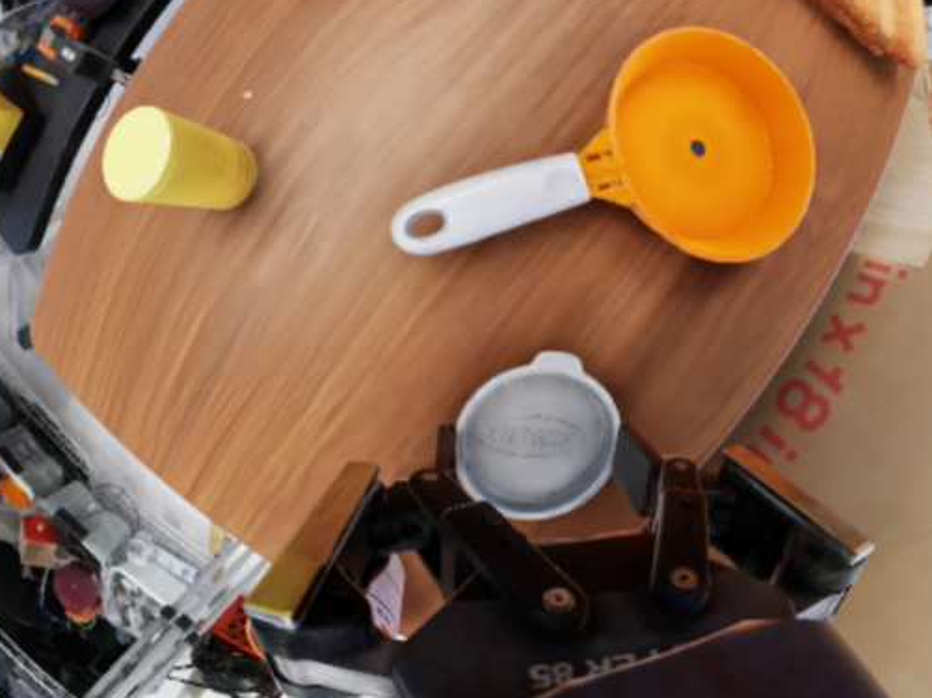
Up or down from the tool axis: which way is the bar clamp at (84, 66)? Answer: Up
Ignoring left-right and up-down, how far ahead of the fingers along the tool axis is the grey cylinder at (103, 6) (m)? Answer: 0.038 m
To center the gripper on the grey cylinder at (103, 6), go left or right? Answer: Left
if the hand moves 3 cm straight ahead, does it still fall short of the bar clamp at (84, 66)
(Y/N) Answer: N
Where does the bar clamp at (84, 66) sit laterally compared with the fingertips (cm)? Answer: Left by 24.1 cm
